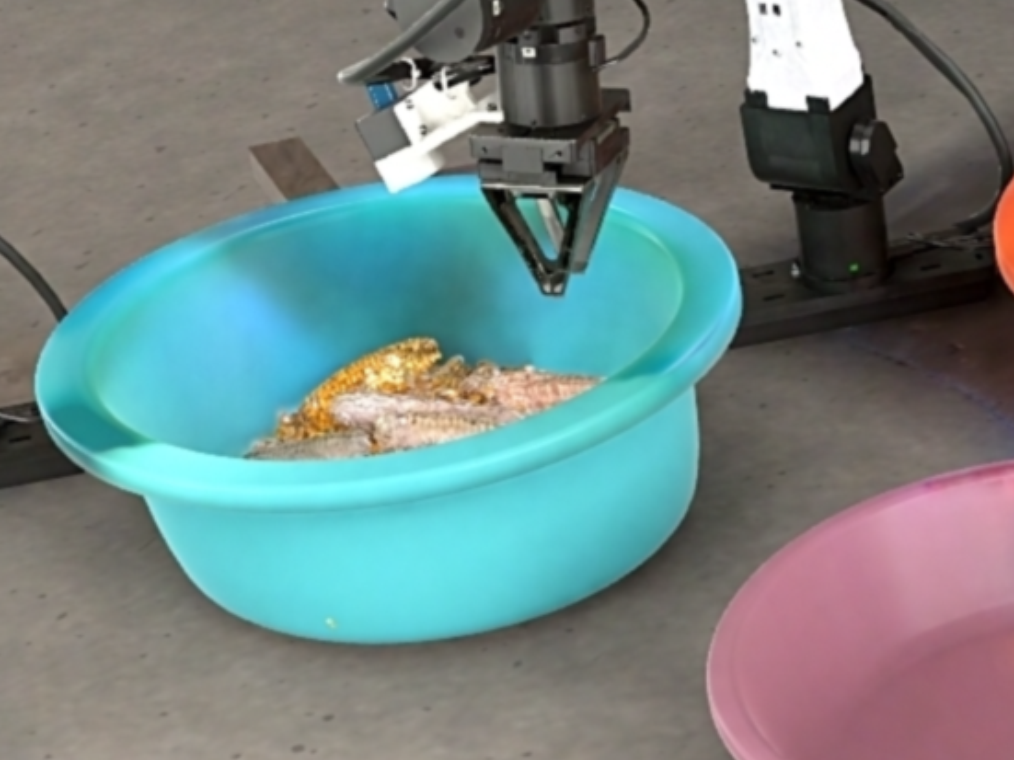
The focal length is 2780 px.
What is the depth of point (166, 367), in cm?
174.1
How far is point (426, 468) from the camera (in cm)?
148.9
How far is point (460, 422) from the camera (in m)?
1.729
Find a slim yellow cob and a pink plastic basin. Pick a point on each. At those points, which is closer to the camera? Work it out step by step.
Slim yellow cob: pixel (317, 420), depth ~ 179.3 cm
Pink plastic basin: pixel (921, 600), depth ~ 154.8 cm
Compare the depths: 154.8 < 179.3
Closer to the camera: pink plastic basin
